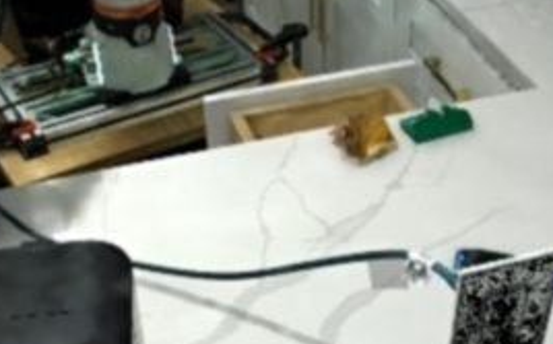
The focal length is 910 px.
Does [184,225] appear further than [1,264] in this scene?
Yes

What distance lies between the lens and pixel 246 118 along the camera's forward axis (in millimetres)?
1498

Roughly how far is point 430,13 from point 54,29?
0.706 metres

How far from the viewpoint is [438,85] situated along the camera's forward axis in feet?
5.740

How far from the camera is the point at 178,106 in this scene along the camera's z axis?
1701 millimetres

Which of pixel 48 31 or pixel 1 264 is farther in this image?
pixel 48 31

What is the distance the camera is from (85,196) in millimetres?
1178

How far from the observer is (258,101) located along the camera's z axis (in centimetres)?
150.9

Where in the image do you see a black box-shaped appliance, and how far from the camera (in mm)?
(60, 316), 639 mm

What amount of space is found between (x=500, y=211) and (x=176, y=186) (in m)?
0.414

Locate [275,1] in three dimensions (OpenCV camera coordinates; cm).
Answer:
(-0.3, -51.4, 281.4)

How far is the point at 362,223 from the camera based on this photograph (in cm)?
111.7

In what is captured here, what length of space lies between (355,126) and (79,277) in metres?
0.621

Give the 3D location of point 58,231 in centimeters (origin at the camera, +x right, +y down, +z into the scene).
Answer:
(-26.8, 7.4, 112.1)

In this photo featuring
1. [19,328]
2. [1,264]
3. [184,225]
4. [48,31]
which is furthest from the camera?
[48,31]

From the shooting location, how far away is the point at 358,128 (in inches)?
47.98

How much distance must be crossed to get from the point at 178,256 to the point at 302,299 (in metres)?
0.165

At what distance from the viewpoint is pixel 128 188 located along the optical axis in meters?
1.190
